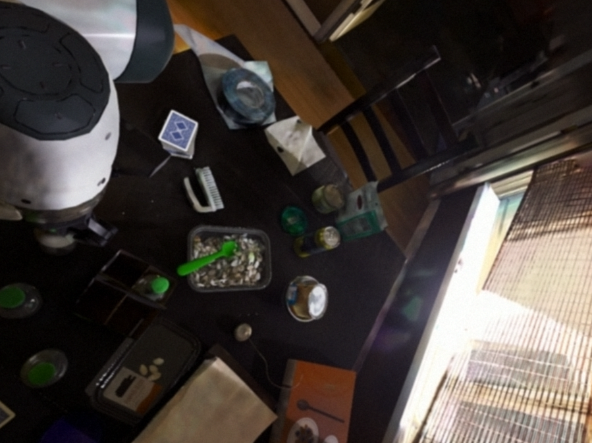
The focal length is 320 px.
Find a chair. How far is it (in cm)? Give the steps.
Location: (438, 110)
Edges: (372, 88), (413, 176)
Size in pixels = √((413 − 372)² + (176 − 88)²) = 97 px
Actual size ≈ 40.1 cm
Depth = focal length × actual size / size in pixels = 320 × 40.1 / 97 = 132.3 cm
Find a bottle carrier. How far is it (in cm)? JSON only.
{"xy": [110, 297], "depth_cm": 60.3}
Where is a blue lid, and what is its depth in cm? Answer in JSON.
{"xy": [60, 441], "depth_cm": 51.3}
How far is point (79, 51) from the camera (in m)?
0.183
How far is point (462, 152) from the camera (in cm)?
120.6
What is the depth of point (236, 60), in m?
0.902
